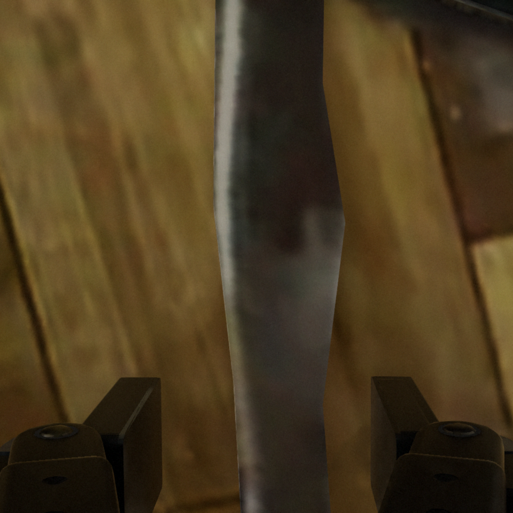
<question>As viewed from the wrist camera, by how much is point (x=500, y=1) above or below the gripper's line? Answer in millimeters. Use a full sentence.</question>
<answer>The TCP, moving up or down in the tool frame to center on point (x=500, y=1), needs to go 84 mm up.</answer>
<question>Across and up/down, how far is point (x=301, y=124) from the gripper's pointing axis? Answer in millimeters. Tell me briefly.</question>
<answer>Go 7 mm to the right and 59 mm up.</answer>
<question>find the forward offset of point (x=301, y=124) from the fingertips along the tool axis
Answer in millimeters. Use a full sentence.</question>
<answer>In the gripper's forward direction, the gap from the tips to point (x=301, y=124) measures 8 mm.</answer>
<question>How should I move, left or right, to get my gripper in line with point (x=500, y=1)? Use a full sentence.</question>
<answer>To bring the tool in line with point (x=500, y=1), nudge it right.</answer>
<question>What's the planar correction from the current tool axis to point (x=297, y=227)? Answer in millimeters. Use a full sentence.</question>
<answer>The lateral and vertical move bringing the gripper in line with point (x=297, y=227) is 6 mm to the right and 38 mm up.</answer>
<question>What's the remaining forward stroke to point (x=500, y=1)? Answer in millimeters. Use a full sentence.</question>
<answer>Ignoring sideways offset, point (x=500, y=1) is ahead of the fingertips along the tool axis by 13 mm.</answer>
